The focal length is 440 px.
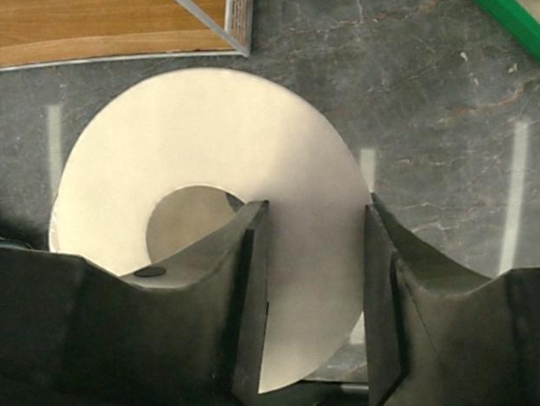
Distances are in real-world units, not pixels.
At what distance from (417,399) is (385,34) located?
0.34 m

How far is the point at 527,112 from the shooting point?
1.140ft

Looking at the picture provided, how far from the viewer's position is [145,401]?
0.05 meters

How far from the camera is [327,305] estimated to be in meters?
0.14

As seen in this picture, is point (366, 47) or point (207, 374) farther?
point (366, 47)

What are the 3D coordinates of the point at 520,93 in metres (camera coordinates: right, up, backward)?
(0.223, 0.096, -0.345)

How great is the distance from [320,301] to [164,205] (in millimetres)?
60

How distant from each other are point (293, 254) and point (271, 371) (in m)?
0.04

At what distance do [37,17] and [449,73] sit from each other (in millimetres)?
394

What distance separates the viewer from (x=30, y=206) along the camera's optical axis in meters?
0.43

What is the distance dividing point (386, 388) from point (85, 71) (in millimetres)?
399

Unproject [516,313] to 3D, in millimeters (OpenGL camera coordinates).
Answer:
(20, -9, -31)

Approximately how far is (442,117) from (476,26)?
8.9 cm

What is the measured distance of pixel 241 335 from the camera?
0.311ft

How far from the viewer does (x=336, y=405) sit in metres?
0.41

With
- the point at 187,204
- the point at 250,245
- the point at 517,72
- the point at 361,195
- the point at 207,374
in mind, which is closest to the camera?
the point at 207,374

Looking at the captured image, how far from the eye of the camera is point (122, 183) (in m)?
0.14

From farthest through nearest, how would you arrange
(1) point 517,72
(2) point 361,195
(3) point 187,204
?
(1) point 517,72, (3) point 187,204, (2) point 361,195

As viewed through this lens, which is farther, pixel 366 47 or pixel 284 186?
pixel 366 47

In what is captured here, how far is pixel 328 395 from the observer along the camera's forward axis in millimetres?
430

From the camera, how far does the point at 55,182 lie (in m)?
0.42

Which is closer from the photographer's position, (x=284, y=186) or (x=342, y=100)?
(x=284, y=186)

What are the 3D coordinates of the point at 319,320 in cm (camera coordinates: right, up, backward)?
(1.5, -3.7, -13.7)
